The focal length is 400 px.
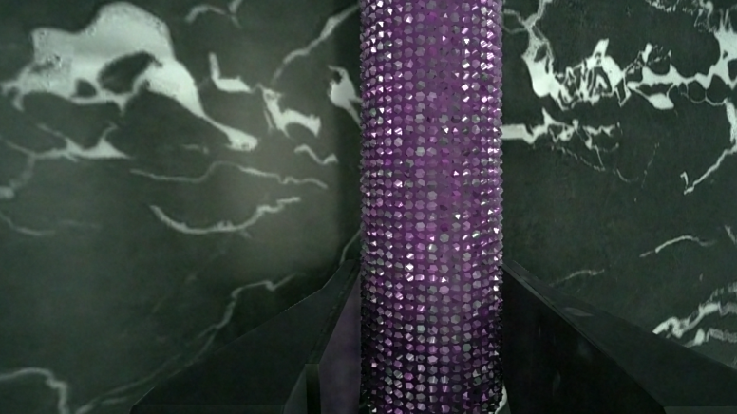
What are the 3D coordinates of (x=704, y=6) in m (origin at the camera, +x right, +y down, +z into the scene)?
(0.154, -0.092, 0.171)

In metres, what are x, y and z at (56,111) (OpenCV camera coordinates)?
(-0.079, -0.024, 0.108)

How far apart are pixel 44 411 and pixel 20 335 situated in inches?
0.88

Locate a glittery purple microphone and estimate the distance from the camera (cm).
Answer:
(430, 178), 9.2 cm

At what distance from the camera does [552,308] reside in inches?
3.34

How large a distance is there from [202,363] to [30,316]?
0.08 metres

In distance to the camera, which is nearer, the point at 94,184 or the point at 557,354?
the point at 557,354

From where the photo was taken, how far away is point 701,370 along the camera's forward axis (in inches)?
2.36

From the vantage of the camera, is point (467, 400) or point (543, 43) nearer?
point (467, 400)

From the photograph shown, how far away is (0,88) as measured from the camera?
0.10m

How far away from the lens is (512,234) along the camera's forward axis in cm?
15.6

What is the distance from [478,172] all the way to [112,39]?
0.10 meters

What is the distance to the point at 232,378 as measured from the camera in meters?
0.06

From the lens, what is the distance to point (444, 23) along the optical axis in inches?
3.45

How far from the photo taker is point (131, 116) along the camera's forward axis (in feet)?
0.37

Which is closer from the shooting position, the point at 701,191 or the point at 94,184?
the point at 94,184

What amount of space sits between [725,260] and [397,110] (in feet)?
0.71

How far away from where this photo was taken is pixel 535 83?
0.491ft
